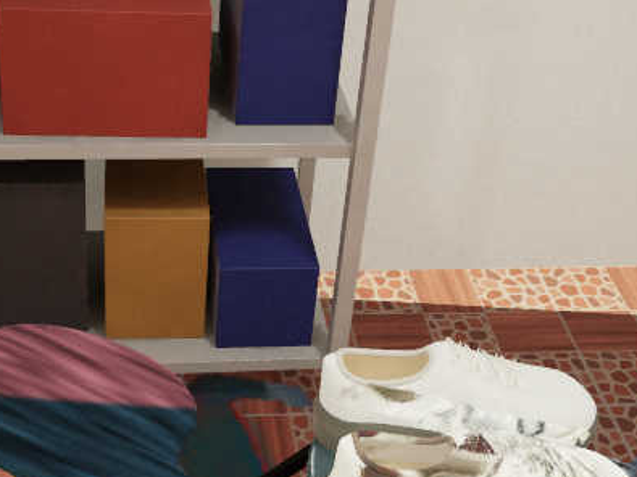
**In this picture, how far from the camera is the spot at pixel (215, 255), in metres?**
1.98 m

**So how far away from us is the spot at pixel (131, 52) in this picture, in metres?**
1.65 m

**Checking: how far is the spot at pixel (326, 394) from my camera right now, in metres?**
1.31 m

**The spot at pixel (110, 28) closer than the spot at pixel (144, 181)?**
yes

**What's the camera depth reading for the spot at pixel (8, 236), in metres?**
1.83 m

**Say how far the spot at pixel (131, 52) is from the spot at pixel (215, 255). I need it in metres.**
0.45 m

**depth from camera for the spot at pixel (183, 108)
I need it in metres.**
1.71 m

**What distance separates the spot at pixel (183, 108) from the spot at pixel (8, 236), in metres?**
0.36 m

